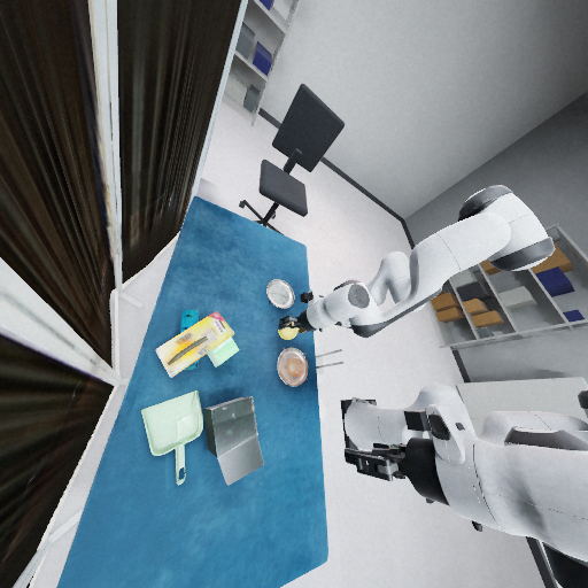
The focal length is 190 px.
Q1. Of the two, the wrapped pastry at (294, 365) and the black box at (242, 454), which one is farther back?
[1] the black box
[2] the wrapped pastry
A1. [2]

Q2. Of the two, the silver plate at (277, 287) and the yellow carded package at (178, 358), which one is farther back?
[1] the silver plate
[2] the yellow carded package
A2. [1]

Q3. Of the two, the spot at pixel (403, 420) and the light green dustpan at (160, 422), which one is farther back?
[1] the light green dustpan at (160, 422)
[2] the spot at pixel (403, 420)
A3. [2]

Q4. Of the two, the light green cube block at (215, 355) and the spot at pixel (512, 498), which one is farther back?
[1] the spot at pixel (512, 498)
[2] the light green cube block at (215, 355)
A4. [2]

Q5. Of the two, the spot at pixel (207, 361) and the spot at pixel (210, 423), which one is farther back?
[1] the spot at pixel (210, 423)
[2] the spot at pixel (207, 361)
A5. [2]

Q6. I'd like the distance from the camera to the spot at pixel (482, 195).
[1] 46.5 cm
[2] 87.3 cm
A6. [1]

